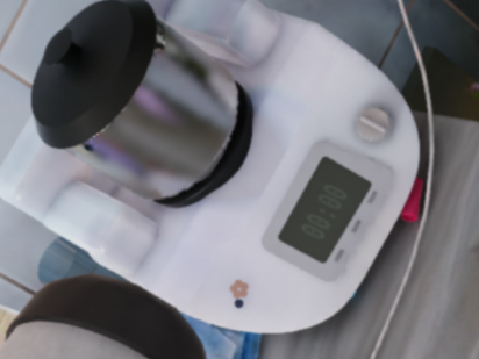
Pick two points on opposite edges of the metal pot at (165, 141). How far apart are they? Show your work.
Physical size ~ 15.4 cm
Edges: (121, 185), (210, 55)
Apparent size = sqrt((210 - 121)**2 + (185 - 55)**2) = 158 px
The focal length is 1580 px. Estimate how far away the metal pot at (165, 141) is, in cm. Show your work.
Depth = focal length * physical size / apparent size = 1580 * 15.4 / 158 = 154.0 cm
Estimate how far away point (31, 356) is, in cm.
75.7
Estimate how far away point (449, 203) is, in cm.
152.4
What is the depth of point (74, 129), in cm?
148.7
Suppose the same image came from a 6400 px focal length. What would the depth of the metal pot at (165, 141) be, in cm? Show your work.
Depth = focal length * physical size / apparent size = 6400 * 15.4 / 158 = 623.8 cm
